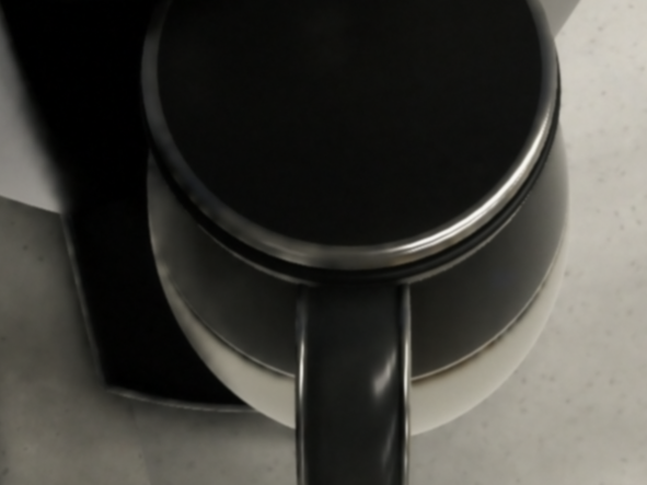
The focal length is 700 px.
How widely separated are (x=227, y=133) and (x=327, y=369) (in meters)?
0.047

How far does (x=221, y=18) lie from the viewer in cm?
13.8

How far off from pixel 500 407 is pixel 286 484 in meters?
0.103

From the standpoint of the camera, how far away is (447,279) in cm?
14.5

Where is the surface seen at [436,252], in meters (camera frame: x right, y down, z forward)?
(0.021, 0.002, 0.128)

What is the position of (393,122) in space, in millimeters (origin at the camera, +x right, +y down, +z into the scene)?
(13, -22, 130)

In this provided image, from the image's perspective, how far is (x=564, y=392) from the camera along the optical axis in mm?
312

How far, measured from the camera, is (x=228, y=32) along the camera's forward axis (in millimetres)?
137

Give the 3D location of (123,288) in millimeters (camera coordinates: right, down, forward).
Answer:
(-89, 21, 331)

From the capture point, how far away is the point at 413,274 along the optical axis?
130 millimetres

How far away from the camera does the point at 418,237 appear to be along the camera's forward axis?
0.410 ft

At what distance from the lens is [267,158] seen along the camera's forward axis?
13.0 centimetres

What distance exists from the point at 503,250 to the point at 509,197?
1.00 inches

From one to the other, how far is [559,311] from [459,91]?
21.9cm

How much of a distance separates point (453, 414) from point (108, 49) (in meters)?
0.217

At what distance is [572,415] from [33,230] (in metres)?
0.268

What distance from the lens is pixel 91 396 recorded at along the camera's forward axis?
0.331 m

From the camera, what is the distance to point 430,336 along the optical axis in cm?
16.2
